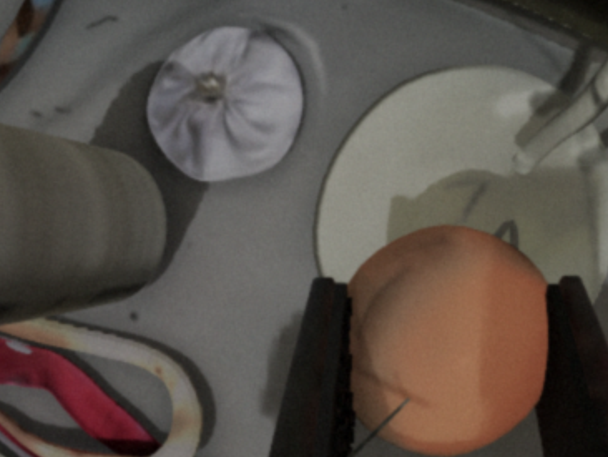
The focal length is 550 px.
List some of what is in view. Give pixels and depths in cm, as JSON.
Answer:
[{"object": "peach pincushion", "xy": [414, 368], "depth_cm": 8.9}]

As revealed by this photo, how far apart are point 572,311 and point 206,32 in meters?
0.137

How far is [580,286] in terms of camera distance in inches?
3.40

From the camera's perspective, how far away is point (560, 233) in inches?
5.90

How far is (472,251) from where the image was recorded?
9.1 centimetres

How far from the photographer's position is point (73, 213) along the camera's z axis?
11.6 cm

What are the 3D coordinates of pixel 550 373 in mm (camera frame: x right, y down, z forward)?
(42, 25, 86)

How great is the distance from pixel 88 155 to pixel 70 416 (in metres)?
0.097

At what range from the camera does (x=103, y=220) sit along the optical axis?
129 millimetres

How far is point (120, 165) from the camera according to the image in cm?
14.9

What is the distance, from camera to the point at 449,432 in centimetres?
9.0

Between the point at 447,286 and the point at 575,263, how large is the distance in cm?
8.2

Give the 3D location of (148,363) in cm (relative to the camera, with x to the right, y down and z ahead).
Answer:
(-5.0, 4.2, 16.9)

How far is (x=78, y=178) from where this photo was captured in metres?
0.121
